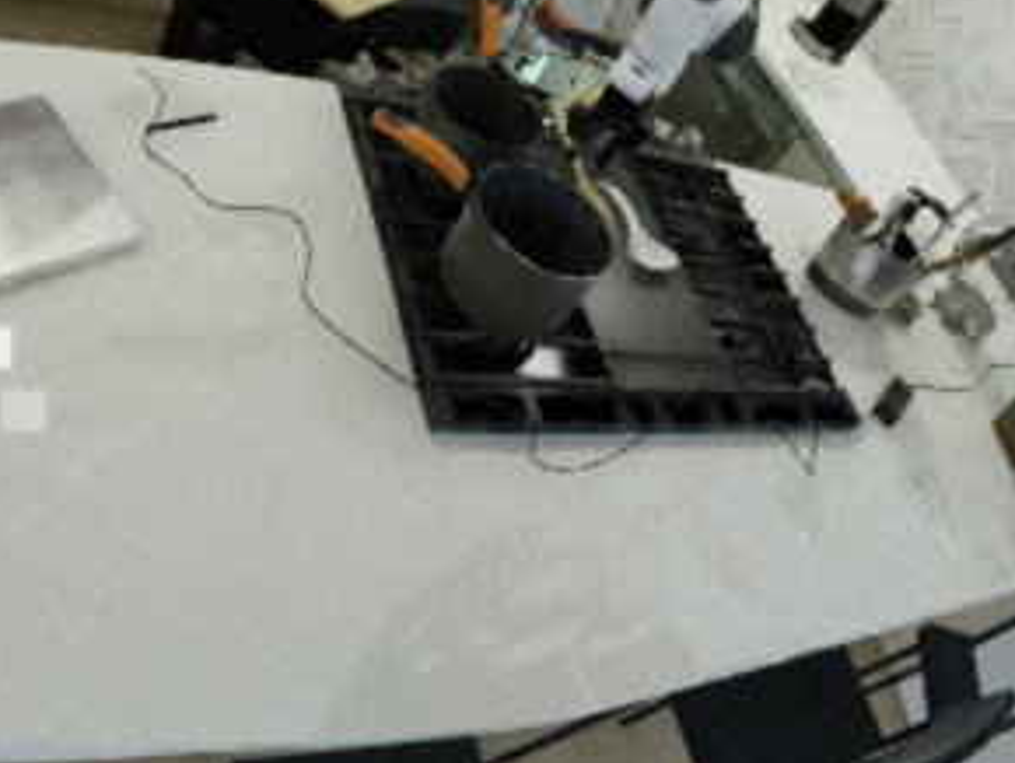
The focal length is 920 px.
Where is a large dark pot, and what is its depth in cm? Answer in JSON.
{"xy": [533, 239], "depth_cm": 120.2}
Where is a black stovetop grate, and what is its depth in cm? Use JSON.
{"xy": [407, 106], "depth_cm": 132.9}
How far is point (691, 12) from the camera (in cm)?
113.9
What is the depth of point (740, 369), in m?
1.34
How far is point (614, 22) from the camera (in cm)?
276.8
